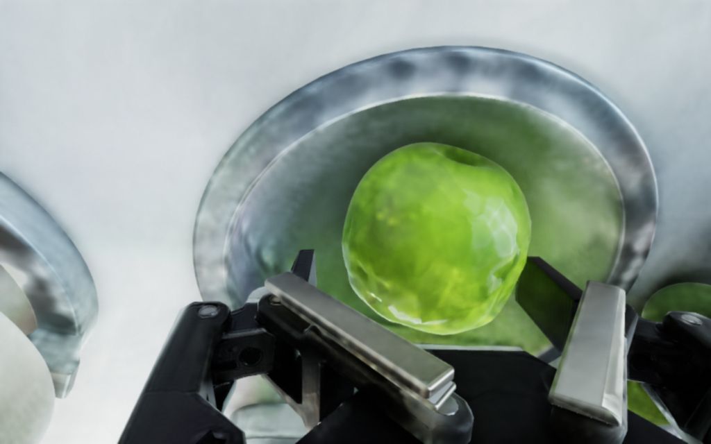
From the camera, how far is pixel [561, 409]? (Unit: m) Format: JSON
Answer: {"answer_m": 0.068}
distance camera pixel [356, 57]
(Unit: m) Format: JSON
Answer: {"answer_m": 0.095}
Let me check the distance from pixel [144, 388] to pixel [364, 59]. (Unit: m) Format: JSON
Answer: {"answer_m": 0.091}
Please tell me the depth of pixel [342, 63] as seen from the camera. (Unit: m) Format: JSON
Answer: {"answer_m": 0.096}
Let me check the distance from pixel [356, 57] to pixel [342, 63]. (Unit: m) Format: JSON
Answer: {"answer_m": 0.004}
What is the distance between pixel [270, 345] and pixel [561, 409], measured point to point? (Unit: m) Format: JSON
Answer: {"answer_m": 0.072}
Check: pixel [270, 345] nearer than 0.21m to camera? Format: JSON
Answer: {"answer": true}
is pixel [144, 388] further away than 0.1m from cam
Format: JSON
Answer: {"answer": false}
